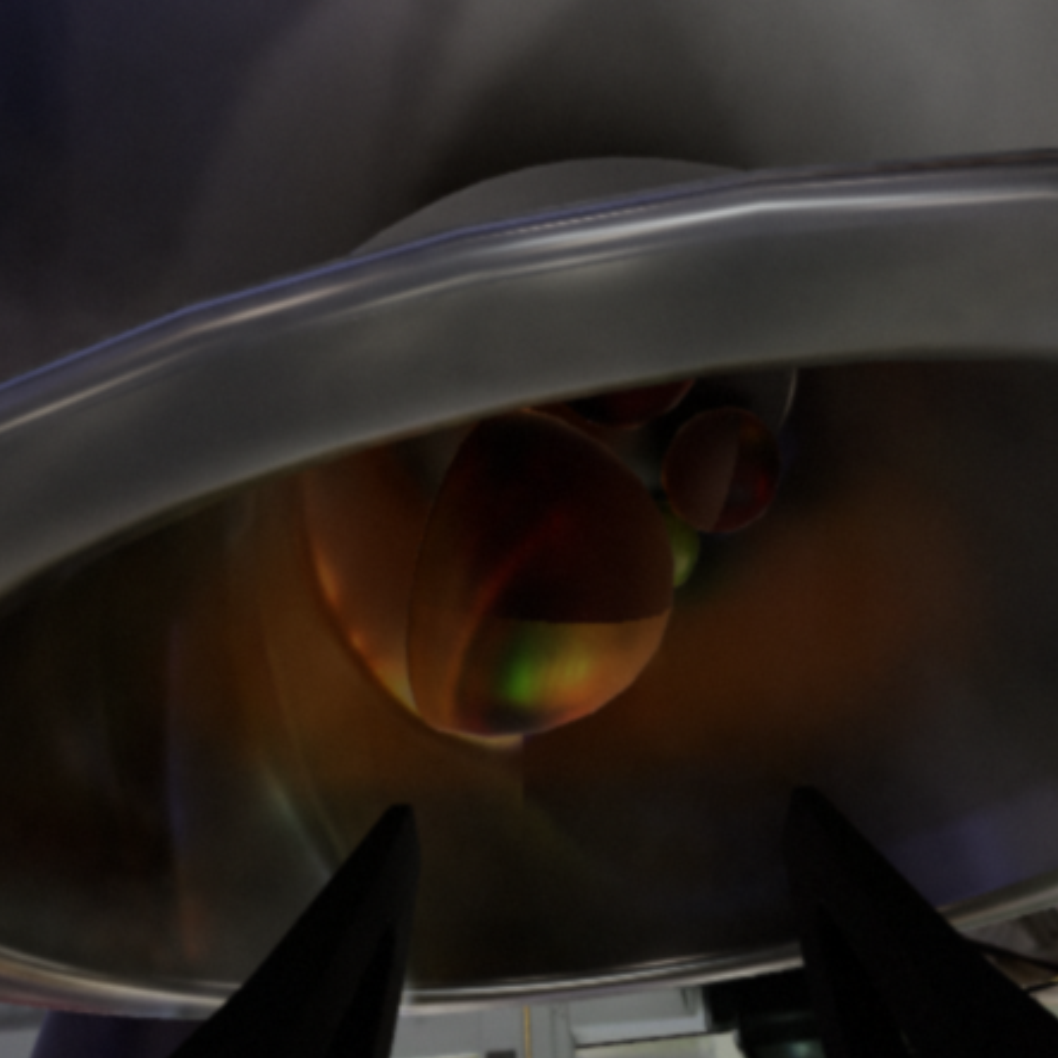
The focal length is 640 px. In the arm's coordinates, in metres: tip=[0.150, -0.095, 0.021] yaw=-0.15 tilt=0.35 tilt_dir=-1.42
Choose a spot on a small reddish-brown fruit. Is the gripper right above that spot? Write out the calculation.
Small reddish-brown fruit: at (734, 450)
Spot straight below the gripper: (582, 666)
Gap right in the picture ≈ 0.038 m
Gap up in the picture ≈ 0.015 m
Picture right, in the arm's axes = (cos(yaw), sin(yaw)) = (cos(-0.15), sin(-0.15)) = (0.989, -0.149)
Picture up, in the arm's axes = (-sin(yaw), cos(yaw)) = (0.149, 0.989)
Move = gap right × picture right + gap up × picture up = 0.038 × (0.989, -0.149) + 0.015 × (0.149, 0.989) = (0.040, 0.009) m
New position = tip + move = (0.150, -0.095) + (0.040, 0.009) = (0.190, -0.086) m
Length of the move = √(0.040² + 0.009²) = 0.041 m
Lined up (within 0.02 m)? 0.041 ≥ 0.02, so no
